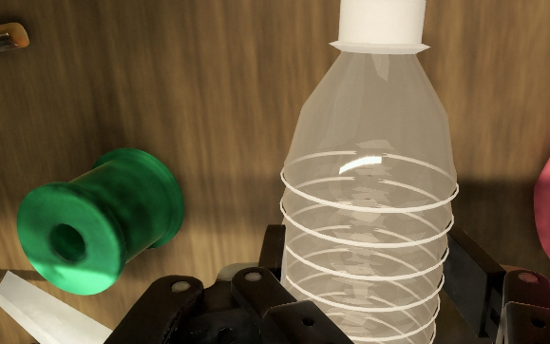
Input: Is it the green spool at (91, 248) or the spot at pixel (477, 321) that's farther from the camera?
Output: In this photo, of the green spool at (91, 248) and the spot at pixel (477, 321), the more distant one is the green spool at (91, 248).
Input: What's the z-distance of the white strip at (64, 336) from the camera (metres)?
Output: The white strip at (64, 336) lies at roughly 0.18 m from the camera.
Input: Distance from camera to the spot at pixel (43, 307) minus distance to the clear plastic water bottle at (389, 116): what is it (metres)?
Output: From the camera, the spot at pixel (43, 307) is more distant than the clear plastic water bottle at (389, 116) by 0.05 m.
